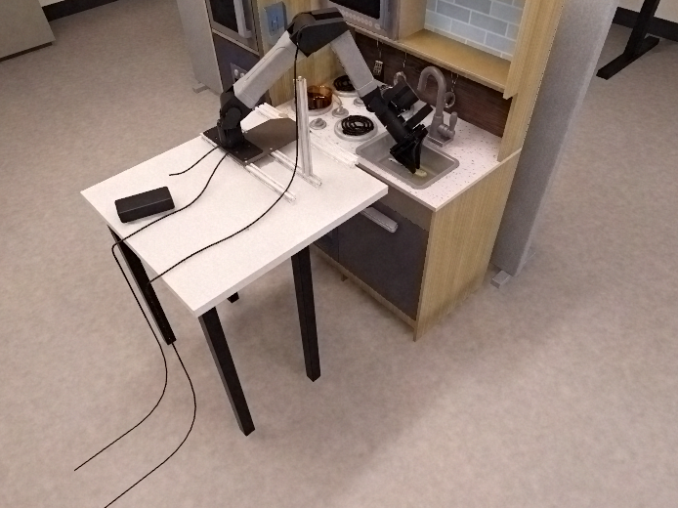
lens-to-black rectangular box @ column 154, row 199 distance	1.22 m
Euclidean point column 466, row 324–point column 659, row 403	0.63 m
the cabinet door @ column 377, row 231 depth estimate	1.56 m
